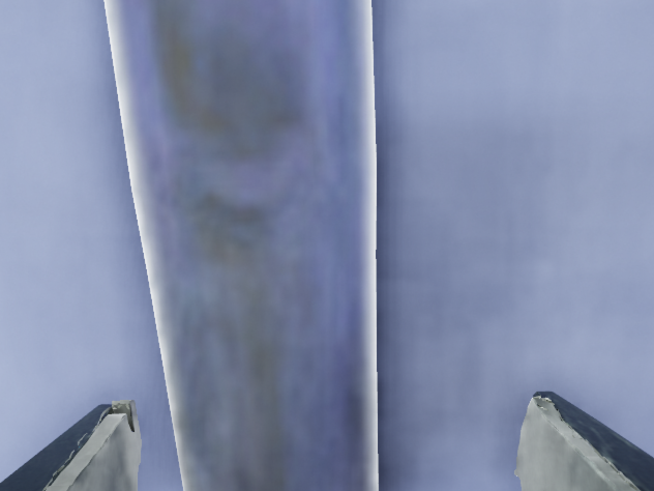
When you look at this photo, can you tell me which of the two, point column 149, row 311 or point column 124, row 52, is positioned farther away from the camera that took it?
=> point column 149, row 311
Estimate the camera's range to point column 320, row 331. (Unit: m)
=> 0.081
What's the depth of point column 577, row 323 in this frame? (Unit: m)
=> 0.114
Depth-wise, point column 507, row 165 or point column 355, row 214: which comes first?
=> point column 355, row 214
